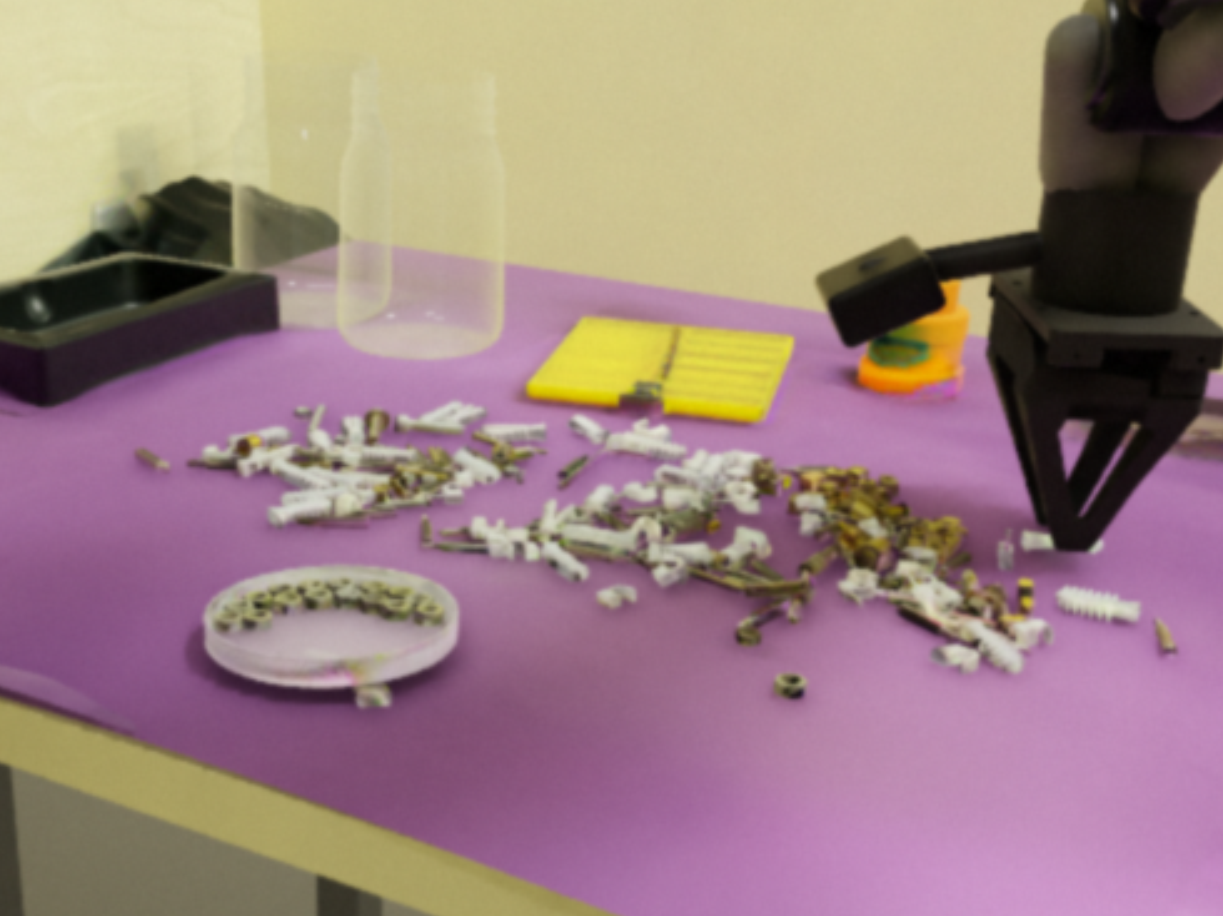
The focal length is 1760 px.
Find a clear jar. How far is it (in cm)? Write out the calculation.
Pixel: (410, 146)
Edge pixels: (420, 68), (420, 358)
Apparent span = 358 − 68 = 290 px
Physical span ≈ 16.6 cm
Depth = focal length × physical span ÷ apparent span = 1760 × 16.6 ÷ 290 = 100.7 cm
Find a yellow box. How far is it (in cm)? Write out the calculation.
Pixel: (697, 358)
Edge pixels: (547, 359), (780, 380)
Apparent span = √((780 − 547)² + (380 − 359)²) = 234 px
Physical span ≈ 12.3 cm
Depth = focal length × physical span ÷ apparent span = 1760 × 12.3 ÷ 234 = 92.5 cm
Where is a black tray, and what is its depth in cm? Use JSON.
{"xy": [23, 328], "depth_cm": 98.4}
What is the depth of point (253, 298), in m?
0.990
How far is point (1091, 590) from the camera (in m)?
0.675
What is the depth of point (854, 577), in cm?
68.7
